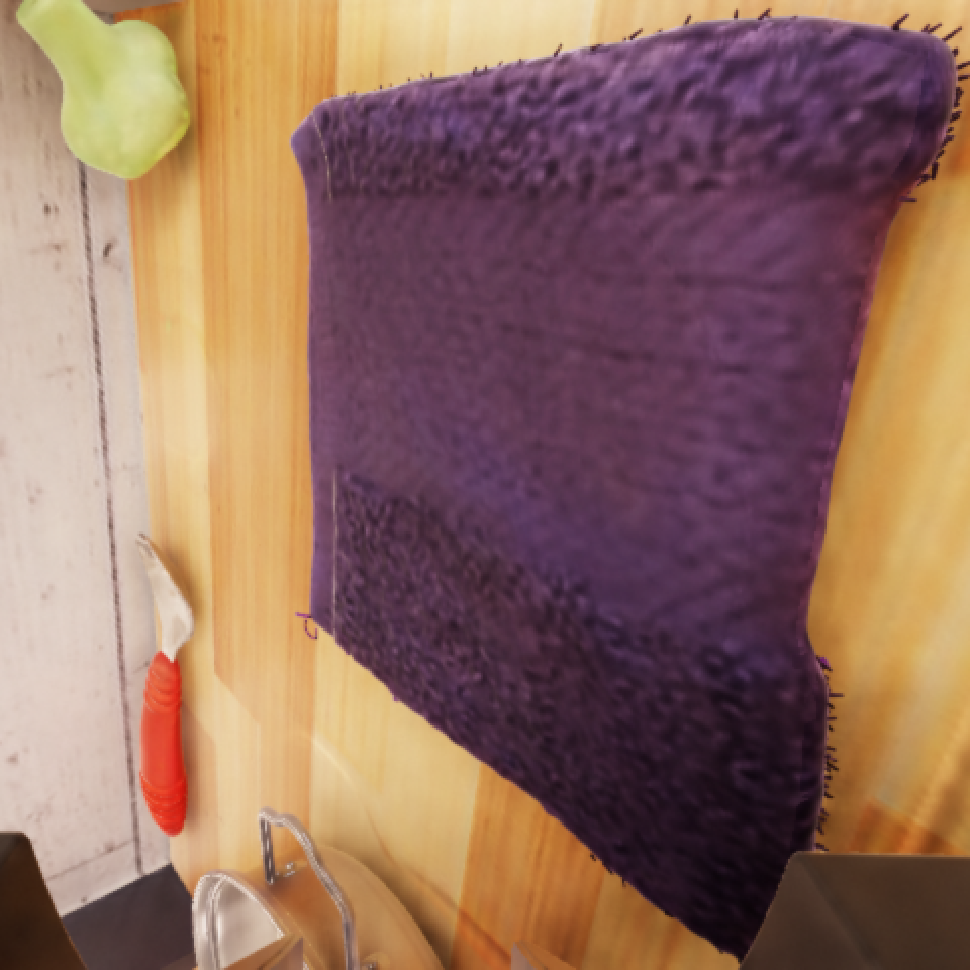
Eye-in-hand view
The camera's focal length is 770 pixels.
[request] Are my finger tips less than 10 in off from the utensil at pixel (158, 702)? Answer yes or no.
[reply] yes
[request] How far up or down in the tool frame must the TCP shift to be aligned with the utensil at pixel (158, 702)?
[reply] down 3.2 cm
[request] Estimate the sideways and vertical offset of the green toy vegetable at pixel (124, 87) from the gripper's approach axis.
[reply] left 6.6 cm, up 15.6 cm
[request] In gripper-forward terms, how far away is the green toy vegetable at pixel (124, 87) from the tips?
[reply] 8.9 cm
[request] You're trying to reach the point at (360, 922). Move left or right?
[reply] left
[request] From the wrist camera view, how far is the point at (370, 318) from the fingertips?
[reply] 11.6 cm
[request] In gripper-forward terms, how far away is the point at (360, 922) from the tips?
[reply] 2.5 cm
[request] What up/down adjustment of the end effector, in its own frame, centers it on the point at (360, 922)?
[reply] down 2.1 cm
